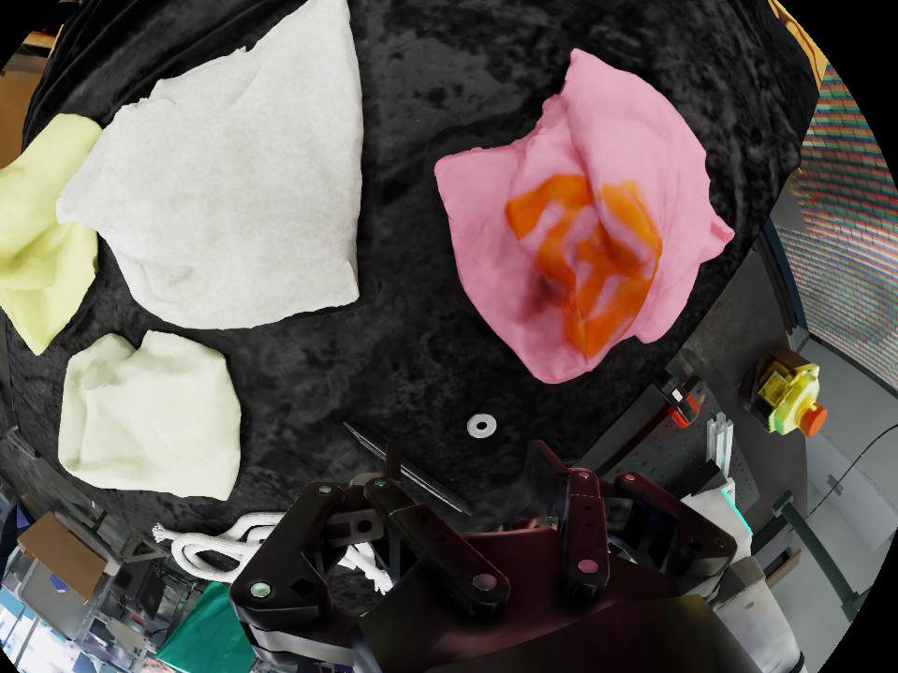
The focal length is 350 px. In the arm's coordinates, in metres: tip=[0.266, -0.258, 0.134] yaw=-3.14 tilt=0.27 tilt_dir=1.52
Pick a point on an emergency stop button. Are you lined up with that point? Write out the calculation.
Emergency stop button: at (785, 383)
Where the gripper would land: (450, 381)
Offset right in the image ≈ 0.380 m
Offset up in the image ≈ 0.003 m
Image right, in the arm's axes = (cos(yaw), sin(yaw)) = (cos(-3.14), sin(-3.14)) = (-1.000, -0.002)
Image up, in the arm's axes = (-sin(yaw), cos(yaw)) = (0.002, -1.000)
Move = offset right * image right + offset up * image up = 0.380 * (-1.000, -0.002) + 0.003 * (0.002, -1.000) = (-0.380, -0.004) m
Target = tip + move = (0.266, -0.258) + (-0.380, -0.004) = (-0.114, -0.262) m
Distance to move = sqrt((-0.380)^2 + (-0.004)^2) = 0.380 m
Lined up (within 0.02 m)? 0.380 >= 0.02, so no
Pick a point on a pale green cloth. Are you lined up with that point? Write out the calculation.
Pale green cloth: at (154, 425)
Where the gripper would land: (450, 381)
Offset right in the image ≈ -0.210 m
Offset up in the image ≈ -0.020 m
Image right, in the arm's axes = (cos(yaw), sin(yaw)) = (cos(-3.14), sin(-3.14)) = (-1.000, -0.002)
Image up, in the arm's axes = (-sin(yaw), cos(yaw)) = (0.002, -1.000)
Move = offset right * image right + offset up * image up = -0.210 * (-1.000, -0.002) + (-0.020) * (0.002, -1.000) = (0.210, 0.020) m
Target = tip + move = (0.266, -0.258) + (0.210, 0.020) = (0.476, -0.238) m
Distance to move = sqrt(0.210^2 + 0.020^2) = 0.211 m
Lined up (within 0.02 m)? 0.211 >= 0.02, so no
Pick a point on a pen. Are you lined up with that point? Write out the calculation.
Pen: at (462, 505)
Where the gripper would land: (450, 381)
Offset right in the image ≈ 0.019 m
Offset up in the image ≈ -0.117 m
Image right, in the arm's axes = (cos(yaw), sin(yaw)) = (cos(-3.14), sin(-3.14)) = (-1.000, -0.002)
Image up, in the arm's axes = (-sin(yaw), cos(yaw)) = (0.002, -1.000)
Move = offset right * image right + offset up * image up = 0.019 * (-1.000, -0.002) + (-0.117) * (0.002, -1.000) = (-0.019, 0.117) m
Target = tip + move = (0.266, -0.258) + (-0.019, 0.117) = (0.247, -0.141) m
Distance to move = sqrt((-0.019)^2 + 0.117^2) = 0.119 m
Lined up (within 0.02 m)? 0.119 >= 0.02, so no
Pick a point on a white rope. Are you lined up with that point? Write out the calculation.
White rope: at (254, 546)
Where the gripper would land: (450, 381)
Offset right in the image ≈ -0.180 m
Offset up in the image ≈ -0.186 m
Image right, in the arm's axes = (cos(yaw), sin(yaw)) = (cos(-3.14), sin(-3.14)) = (-1.000, -0.002)
Image up, in the arm's axes = (-sin(yaw), cos(yaw)) = (0.002, -1.000)
Move = offset right * image right + offset up * image up = -0.180 * (-1.000, -0.002) + (-0.186) * (0.002, -1.000) = (0.180, 0.186) m
Target = tip + move = (0.266, -0.258) + (0.180, 0.186) = (0.446, -0.072) m
Distance to move = sqrt(0.180^2 + 0.186^2) = 0.259 m
Lined up (within 0.02 m)? 0.259 >= 0.02, so no
